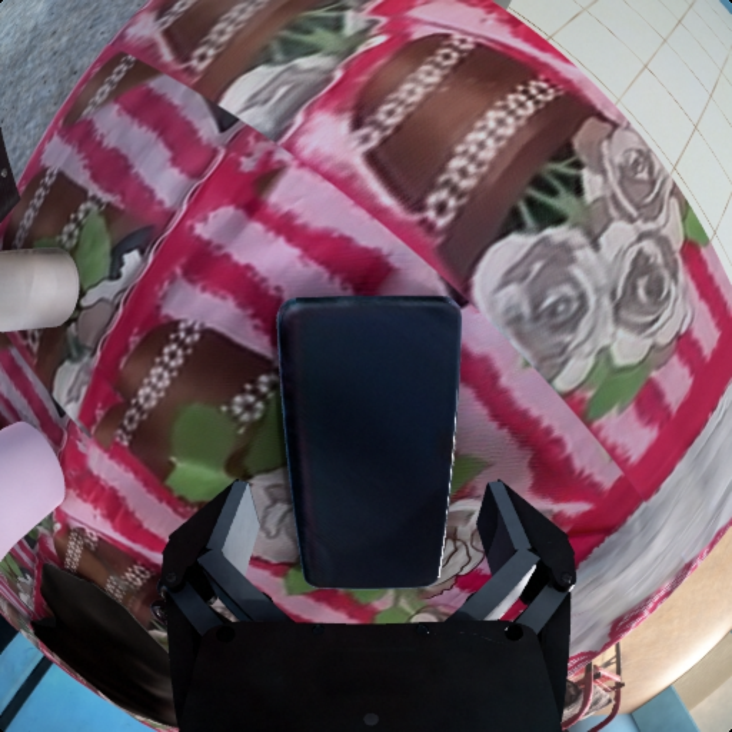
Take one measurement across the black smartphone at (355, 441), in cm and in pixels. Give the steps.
Actual size ~ 7.7 cm
Opposite edges: (285, 441), (456, 441)
Apparent size = 456 - 285 = 171 px
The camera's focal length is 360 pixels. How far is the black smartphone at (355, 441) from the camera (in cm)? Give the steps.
Distance from the camera = focal length * actual size / apparent size = 360 * 7.7 / 171 = 16.2 cm
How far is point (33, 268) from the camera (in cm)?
11.3
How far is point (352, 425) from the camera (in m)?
0.153
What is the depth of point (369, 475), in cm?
15.8
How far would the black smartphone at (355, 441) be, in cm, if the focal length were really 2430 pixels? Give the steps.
Distance from the camera = focal length * actual size / apparent size = 2430 * 7.7 / 171 = 109.4 cm
